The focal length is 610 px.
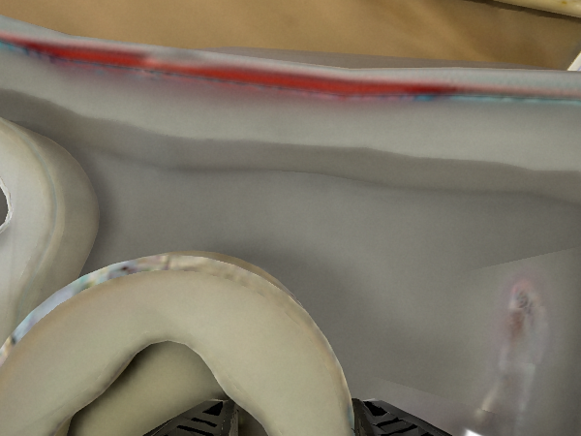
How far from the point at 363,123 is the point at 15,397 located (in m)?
0.091

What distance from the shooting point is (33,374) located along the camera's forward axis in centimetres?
9.7

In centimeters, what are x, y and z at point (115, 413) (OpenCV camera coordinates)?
(-3.2, 3.5, 11.0)

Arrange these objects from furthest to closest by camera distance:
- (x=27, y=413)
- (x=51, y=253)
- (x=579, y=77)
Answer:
1. (x=51, y=253)
2. (x=579, y=77)
3. (x=27, y=413)

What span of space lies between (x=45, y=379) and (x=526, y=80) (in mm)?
106

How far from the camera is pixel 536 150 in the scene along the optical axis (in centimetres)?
14.8

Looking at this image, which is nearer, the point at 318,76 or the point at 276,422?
the point at 276,422

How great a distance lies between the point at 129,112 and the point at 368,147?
61 millimetres

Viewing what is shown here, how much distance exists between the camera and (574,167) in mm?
156

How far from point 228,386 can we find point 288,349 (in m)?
0.012

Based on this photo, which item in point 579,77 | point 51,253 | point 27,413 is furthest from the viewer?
point 51,253

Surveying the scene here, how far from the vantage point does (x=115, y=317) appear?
0.098 metres

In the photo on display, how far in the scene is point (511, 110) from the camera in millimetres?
129

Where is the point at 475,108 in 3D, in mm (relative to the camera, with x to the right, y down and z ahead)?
(39, -23, 129)

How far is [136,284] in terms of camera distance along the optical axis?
0.098m

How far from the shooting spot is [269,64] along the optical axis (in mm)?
127

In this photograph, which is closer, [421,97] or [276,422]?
[276,422]

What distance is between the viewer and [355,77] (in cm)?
12.7

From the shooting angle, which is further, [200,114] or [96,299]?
[200,114]

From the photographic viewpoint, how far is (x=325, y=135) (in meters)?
0.150

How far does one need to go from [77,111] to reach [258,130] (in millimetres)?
47

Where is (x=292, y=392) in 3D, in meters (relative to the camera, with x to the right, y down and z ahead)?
(0.000, 0.028, 0.099)

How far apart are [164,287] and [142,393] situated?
25 mm
